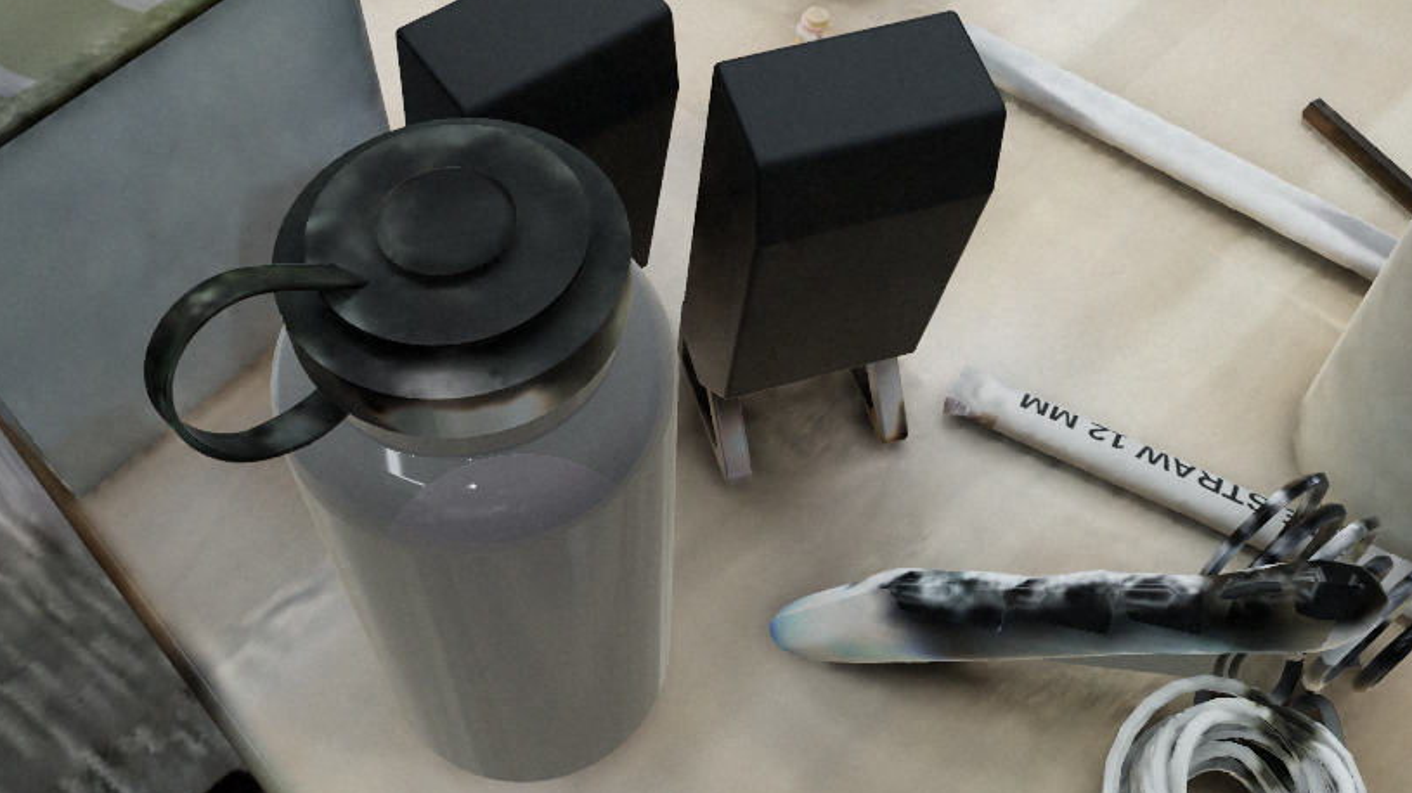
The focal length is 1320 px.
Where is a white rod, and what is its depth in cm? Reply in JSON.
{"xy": [1284, 201], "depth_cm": 49.5}
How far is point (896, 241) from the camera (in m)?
0.36
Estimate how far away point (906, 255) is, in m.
0.37
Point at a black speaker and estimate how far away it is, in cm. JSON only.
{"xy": [829, 180], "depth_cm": 33.1}
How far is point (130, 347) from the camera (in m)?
0.44
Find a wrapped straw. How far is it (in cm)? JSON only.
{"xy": [1064, 430], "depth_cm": 44.9}
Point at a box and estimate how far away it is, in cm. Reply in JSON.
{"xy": [49, 7], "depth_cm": 37.3}
